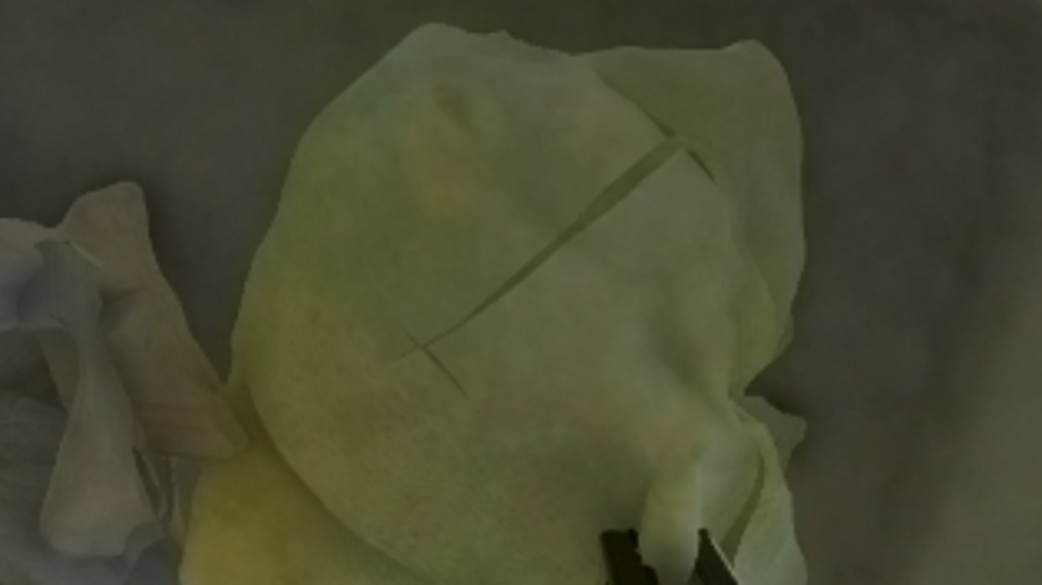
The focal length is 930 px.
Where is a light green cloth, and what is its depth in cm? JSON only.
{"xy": [474, 242], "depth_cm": 15.3}
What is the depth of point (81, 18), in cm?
21.7
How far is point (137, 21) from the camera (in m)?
0.218
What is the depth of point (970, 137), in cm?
23.5
